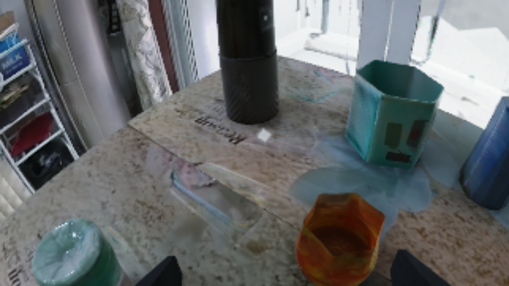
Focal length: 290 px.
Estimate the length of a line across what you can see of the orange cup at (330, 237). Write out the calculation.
True size ≈ 5.7 cm
Opposite edges: (300, 228), (377, 253)
Size in the image = √((377 − 300)² + (253 − 228)²) = 81 px
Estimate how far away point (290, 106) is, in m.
0.411
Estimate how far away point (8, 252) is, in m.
0.227
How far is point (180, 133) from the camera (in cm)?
36.9
